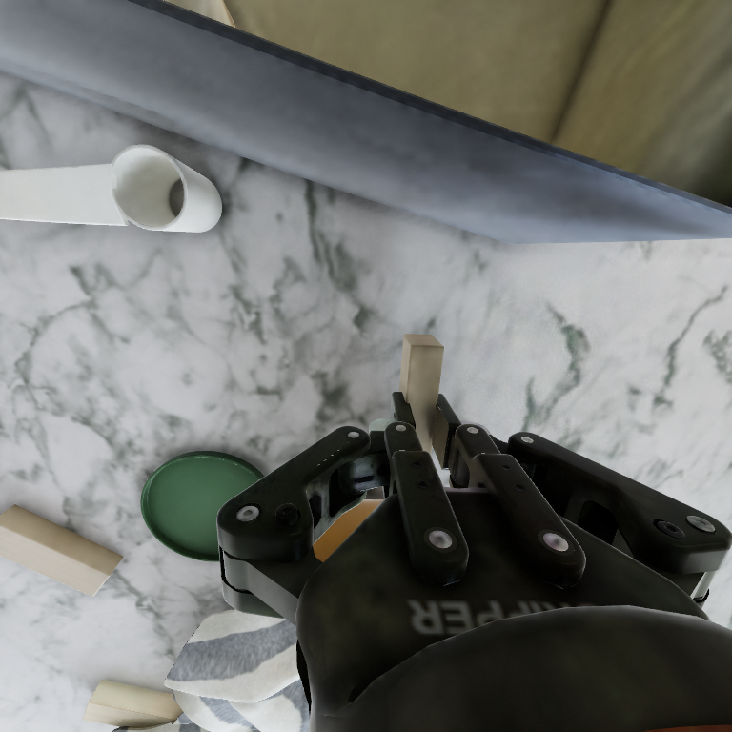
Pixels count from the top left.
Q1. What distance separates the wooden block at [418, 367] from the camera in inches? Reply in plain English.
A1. In this image, the depth of the wooden block at [418, 367] is roughly 5.8 in.

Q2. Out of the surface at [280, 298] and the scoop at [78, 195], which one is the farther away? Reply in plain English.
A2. For the surface at [280, 298] versus the scoop at [78, 195], the deeper object is the surface at [280, 298].

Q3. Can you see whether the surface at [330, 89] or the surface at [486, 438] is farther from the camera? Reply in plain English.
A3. Checking the surface at [330, 89] against the surface at [486, 438], the farther from the camera turns out to be the surface at [486, 438].

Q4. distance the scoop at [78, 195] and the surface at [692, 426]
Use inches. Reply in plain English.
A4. The estimated distance from the surface at [692, 426] to the scoop at [78, 195] is 14.1 in.

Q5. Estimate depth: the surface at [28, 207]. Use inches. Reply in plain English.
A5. Along the camera's viewing axis, the surface at [28, 207] is 5.0 in out.

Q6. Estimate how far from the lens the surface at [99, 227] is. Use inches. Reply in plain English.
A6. The surface at [99, 227] sits 6.5 in from the camera.

